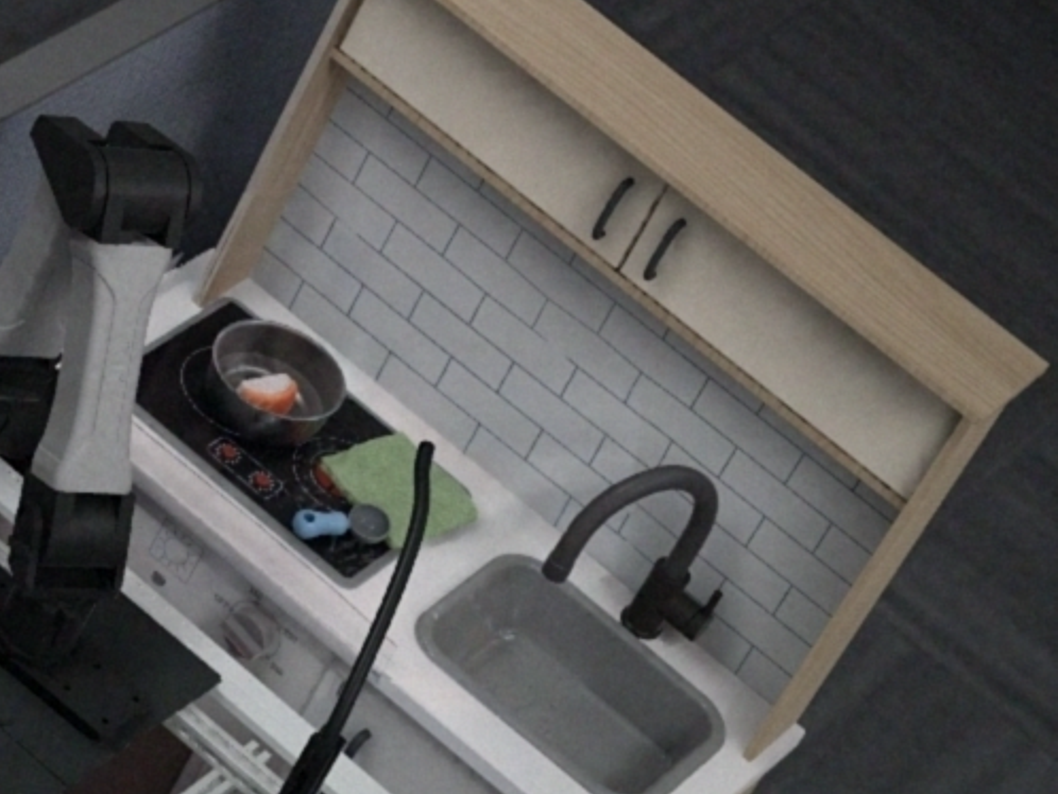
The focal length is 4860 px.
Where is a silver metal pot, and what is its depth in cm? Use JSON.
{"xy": [243, 344], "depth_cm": 408.8}
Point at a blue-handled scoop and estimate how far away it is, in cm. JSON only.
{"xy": [362, 521], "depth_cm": 400.7}
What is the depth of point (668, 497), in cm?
403.1
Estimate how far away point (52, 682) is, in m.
3.716
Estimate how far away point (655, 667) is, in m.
4.029
